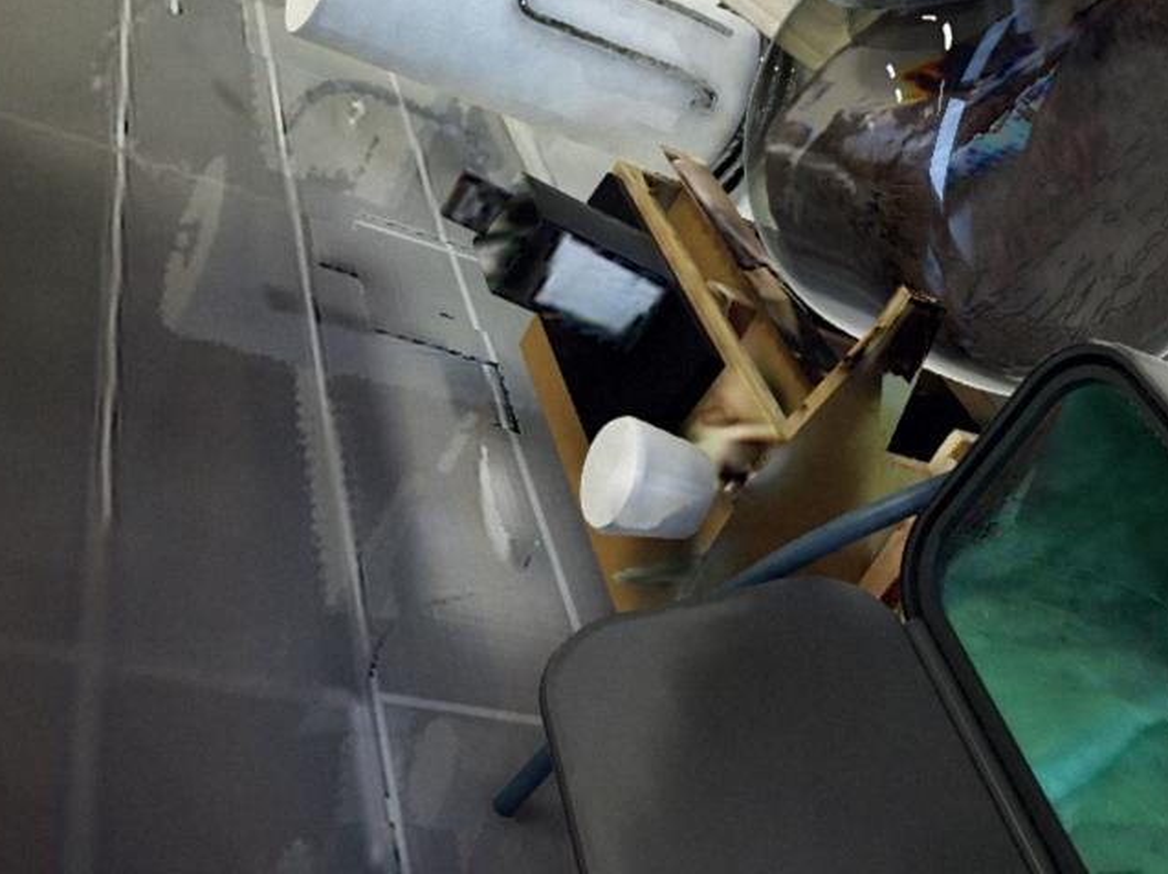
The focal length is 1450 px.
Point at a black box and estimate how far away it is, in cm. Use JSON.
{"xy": [527, 255], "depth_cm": 62.2}
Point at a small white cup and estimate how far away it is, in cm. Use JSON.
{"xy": [672, 499], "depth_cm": 58.8}
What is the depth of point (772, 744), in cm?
40.8
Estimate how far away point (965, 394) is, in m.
0.748
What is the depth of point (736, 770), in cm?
40.1
